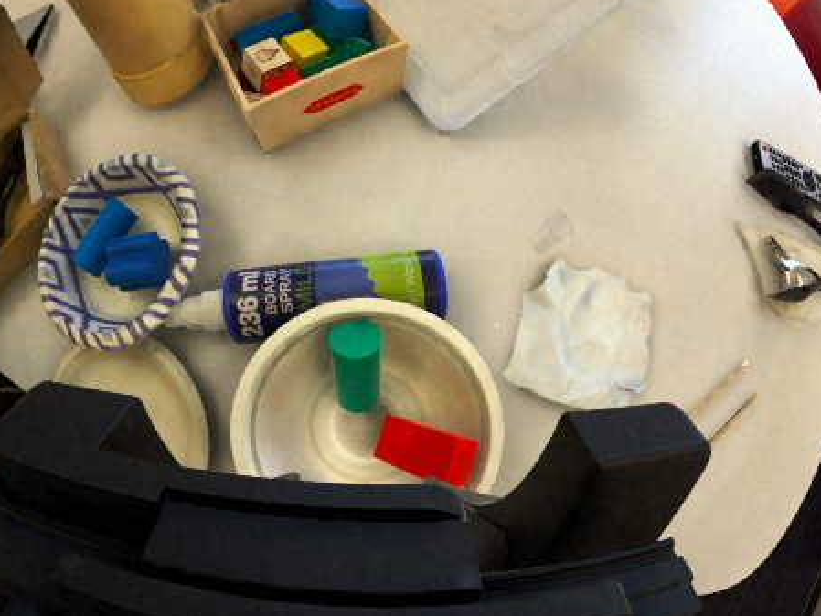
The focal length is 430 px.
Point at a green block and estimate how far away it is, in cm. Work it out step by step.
Position in the image: (355, 377)
Opposite edges: (332, 366), (382, 366)
Size in the image = 382 − 332 = 50 px
Actual size ≈ 2.8 cm
Distance from the camera = focal length × actual size / size in the image = 430 × 2.8 / 50 = 24.1 cm
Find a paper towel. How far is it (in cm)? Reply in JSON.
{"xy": [576, 324], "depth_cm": 30.1}
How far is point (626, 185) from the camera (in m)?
0.339
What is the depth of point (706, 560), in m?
0.256
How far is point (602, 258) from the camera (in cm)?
32.0
